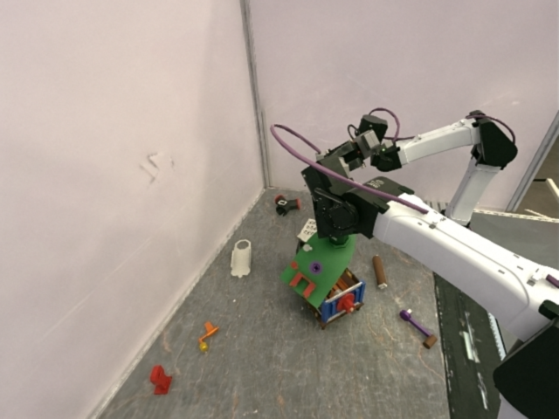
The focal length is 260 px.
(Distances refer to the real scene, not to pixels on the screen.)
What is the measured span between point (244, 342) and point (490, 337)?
0.615 meters

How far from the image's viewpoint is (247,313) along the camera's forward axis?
754 millimetres

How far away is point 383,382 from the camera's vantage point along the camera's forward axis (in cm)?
59.0

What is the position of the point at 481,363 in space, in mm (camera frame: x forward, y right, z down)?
(603, 464, 354)

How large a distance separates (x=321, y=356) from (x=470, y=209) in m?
0.575

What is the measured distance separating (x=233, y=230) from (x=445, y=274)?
879mm

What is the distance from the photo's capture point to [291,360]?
25.32 inches

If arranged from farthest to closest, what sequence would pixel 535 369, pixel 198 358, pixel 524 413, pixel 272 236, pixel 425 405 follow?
pixel 272 236
pixel 198 358
pixel 425 405
pixel 524 413
pixel 535 369

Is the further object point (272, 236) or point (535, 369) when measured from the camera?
point (272, 236)

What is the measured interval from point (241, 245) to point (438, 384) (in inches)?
27.01

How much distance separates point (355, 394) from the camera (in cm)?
57.5

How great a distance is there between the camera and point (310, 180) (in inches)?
17.23

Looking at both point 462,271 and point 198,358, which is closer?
point 462,271

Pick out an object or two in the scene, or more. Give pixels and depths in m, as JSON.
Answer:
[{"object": "blue rectangular plate", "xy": [354, 290], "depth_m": 0.672}, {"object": "off-white elongated plate", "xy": [244, 258], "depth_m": 0.924}, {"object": "green boat-shaped panel", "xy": [327, 257], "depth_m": 0.626}, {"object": "handle", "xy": [376, 260], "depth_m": 0.842}, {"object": "dark grey branching pipe", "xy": [291, 204], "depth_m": 1.110}, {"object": "red upright bracket", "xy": [162, 385], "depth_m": 0.594}]

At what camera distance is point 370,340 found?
66.6 cm

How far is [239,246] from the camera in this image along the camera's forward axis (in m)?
0.981

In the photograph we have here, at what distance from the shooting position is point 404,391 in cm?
57.3

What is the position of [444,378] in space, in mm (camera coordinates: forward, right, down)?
(588, 368, 378)
